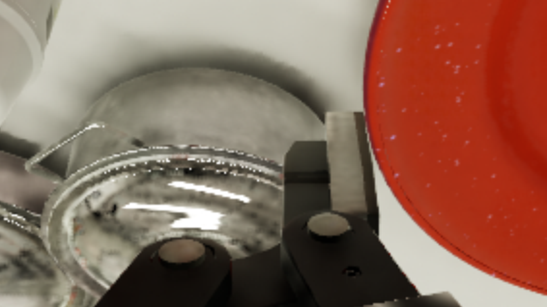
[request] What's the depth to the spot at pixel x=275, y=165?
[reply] Maybe 27.1 centimetres.
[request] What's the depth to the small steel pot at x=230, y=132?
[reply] Maybe 27.7 centimetres.
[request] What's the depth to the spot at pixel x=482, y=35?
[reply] Maybe 26.5 centimetres.
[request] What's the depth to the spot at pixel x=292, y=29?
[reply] Maybe 28.4 centimetres.
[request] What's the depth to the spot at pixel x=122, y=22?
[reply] Maybe 28.4 centimetres.
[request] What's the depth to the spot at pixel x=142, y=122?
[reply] Maybe 28.1 centimetres.
